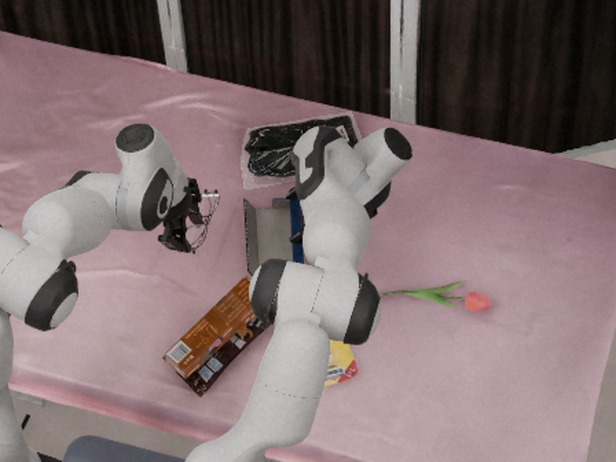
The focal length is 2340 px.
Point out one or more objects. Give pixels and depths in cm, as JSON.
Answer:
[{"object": "brown snack bag", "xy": [206, 378], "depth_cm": 431.9}, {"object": "brown cookie box", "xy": [234, 316], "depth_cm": 429.0}, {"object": "red tulip", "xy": [477, 305], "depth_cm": 436.3}]

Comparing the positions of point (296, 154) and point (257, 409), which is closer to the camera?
point (257, 409)

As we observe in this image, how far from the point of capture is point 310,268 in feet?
12.556

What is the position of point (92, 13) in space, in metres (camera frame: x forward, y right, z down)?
(4.808, -0.442, -0.447)

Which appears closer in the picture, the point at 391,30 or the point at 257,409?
the point at 257,409

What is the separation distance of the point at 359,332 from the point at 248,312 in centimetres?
54.2

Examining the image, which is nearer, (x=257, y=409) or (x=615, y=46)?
(x=257, y=409)

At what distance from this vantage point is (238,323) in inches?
169.71

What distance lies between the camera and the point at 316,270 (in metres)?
3.828

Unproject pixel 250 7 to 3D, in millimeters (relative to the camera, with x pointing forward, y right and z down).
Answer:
(4730, -115, -451)

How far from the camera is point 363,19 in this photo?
4677mm

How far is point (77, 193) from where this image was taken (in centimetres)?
377.2

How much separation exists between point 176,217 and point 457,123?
1007mm

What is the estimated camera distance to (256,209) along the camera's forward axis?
4501 millimetres

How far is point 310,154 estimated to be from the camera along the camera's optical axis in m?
4.080

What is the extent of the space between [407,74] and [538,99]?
0.362 m

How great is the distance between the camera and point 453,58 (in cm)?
476.9

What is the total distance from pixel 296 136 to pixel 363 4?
1.004ft
